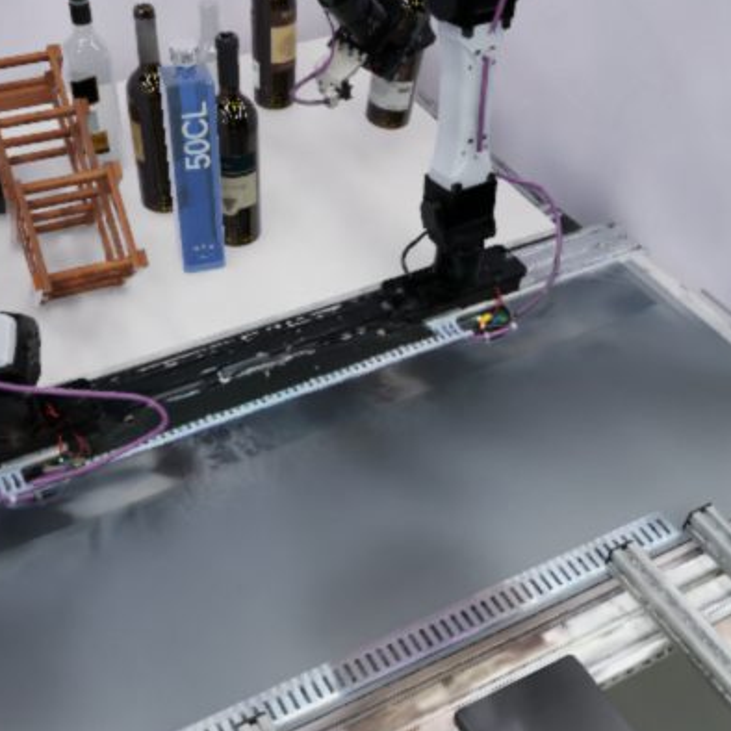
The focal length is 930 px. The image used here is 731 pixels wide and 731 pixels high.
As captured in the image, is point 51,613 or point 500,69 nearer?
point 51,613

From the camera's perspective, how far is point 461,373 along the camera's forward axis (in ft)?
3.907

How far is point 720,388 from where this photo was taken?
1200mm

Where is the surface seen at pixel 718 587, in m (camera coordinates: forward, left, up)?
(0.982, -0.369, -0.234)

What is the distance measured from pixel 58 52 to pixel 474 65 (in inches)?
22.23

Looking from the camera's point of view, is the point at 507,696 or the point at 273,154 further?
the point at 273,154

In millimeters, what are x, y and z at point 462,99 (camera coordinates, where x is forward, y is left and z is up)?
(1119, -110, 305)

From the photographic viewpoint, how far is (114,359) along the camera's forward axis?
1.174 meters

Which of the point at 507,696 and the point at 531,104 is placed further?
the point at 531,104

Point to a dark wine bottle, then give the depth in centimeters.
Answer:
(277,30), 154.5 centimeters

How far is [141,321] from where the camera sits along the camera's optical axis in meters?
1.228

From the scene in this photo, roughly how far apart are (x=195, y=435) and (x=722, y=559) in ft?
1.960

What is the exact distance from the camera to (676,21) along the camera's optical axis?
1.260m

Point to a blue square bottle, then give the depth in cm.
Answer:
(186, 93), 113.2 cm

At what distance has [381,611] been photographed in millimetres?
927

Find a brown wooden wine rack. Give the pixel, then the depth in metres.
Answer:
(123, 264), 1.061 metres

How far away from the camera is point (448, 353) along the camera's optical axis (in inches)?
47.92

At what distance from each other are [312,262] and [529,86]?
49.0 centimetres

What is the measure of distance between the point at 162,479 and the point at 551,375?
1.663 ft

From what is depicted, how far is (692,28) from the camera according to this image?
48.84 inches
